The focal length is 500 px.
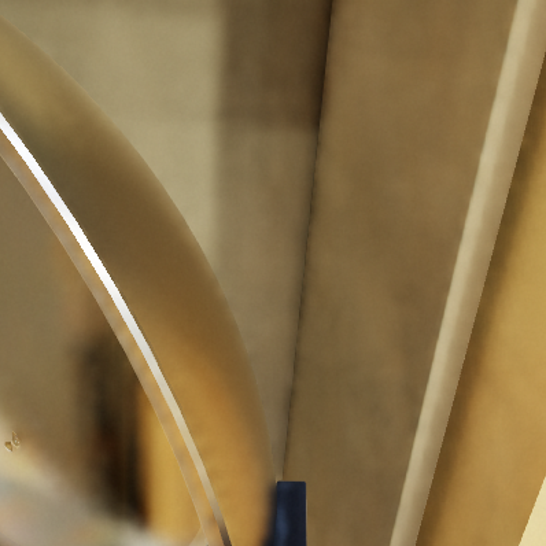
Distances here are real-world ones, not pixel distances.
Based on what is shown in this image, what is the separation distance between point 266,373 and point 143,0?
226 mm

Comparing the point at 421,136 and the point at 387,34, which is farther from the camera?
the point at 387,34

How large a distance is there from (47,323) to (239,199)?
15.2 cm

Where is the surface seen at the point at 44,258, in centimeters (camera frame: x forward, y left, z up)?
(14.6, 6.5, 0.4)

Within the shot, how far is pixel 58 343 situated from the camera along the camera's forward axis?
6.16 inches

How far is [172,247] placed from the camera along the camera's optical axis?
3.35 inches

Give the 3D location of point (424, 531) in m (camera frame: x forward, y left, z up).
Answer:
(0.172, -0.054, -0.092)

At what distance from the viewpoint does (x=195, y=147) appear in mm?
273

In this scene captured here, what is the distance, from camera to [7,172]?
0.141m

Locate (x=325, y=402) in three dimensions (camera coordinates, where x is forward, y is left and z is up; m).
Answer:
(0.252, -0.027, -0.066)

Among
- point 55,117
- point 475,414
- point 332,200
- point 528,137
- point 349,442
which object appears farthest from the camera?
point 332,200

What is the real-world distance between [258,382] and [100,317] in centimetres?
20.8

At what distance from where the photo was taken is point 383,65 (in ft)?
0.592

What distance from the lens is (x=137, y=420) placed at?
151 mm

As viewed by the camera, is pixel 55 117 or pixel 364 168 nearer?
pixel 55 117

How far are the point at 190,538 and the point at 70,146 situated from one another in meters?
0.134

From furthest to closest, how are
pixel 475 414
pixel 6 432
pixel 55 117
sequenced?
pixel 6 432
pixel 475 414
pixel 55 117

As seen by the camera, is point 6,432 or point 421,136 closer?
point 421,136

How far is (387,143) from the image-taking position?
0.175 m

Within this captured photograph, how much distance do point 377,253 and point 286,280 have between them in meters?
0.133

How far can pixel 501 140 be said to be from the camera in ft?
0.375

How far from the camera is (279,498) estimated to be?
108mm

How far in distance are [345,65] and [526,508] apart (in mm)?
192
